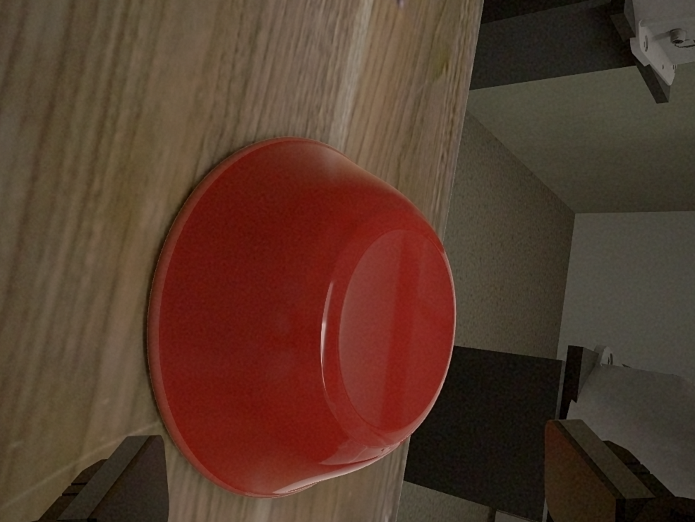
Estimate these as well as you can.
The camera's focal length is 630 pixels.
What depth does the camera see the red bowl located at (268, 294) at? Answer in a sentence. Along the camera's viewing axis, the red bowl located at (268, 294) is 219 mm out.
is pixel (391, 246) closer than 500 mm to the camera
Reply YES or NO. YES
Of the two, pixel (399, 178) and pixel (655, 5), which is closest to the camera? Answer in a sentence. When pixel (399, 178) and pixel (655, 5) are compared by distance to the camera, the closer is pixel (399, 178).
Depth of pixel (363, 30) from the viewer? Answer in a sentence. From the viewpoint of this photo, pixel (363, 30) is 321 mm away.
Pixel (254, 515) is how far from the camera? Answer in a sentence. Pixel (254, 515) is at a depth of 274 mm.
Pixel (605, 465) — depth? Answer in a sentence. The range from the camera to pixel (605, 465) is 115 mm.
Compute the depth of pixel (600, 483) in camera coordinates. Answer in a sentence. Pixel (600, 483) appears at a camera distance of 109 mm.
